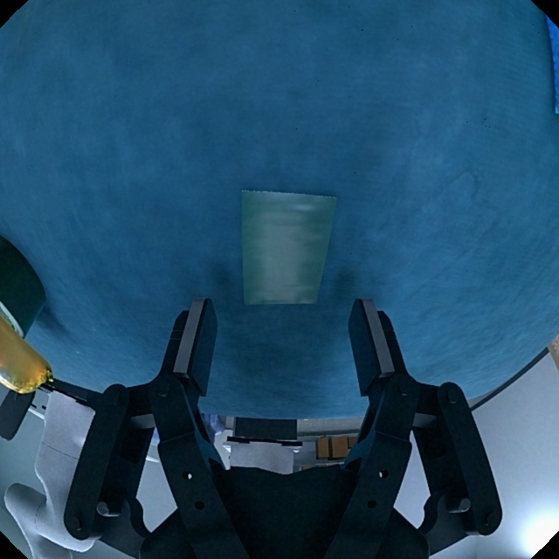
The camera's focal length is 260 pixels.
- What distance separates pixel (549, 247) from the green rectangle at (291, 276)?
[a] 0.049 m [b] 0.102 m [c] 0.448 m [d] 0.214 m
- d
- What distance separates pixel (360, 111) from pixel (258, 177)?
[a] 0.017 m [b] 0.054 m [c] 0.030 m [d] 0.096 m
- b
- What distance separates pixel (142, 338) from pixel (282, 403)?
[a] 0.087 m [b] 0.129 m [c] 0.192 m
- c
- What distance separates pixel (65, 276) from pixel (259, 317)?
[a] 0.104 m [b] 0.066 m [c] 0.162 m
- c
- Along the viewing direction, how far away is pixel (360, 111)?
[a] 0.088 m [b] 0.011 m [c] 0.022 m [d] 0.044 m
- a
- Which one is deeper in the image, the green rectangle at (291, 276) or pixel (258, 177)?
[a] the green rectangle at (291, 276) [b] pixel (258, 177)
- a
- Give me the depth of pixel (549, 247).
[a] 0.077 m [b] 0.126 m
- b
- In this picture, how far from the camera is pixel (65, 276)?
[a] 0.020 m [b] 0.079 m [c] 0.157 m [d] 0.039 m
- c
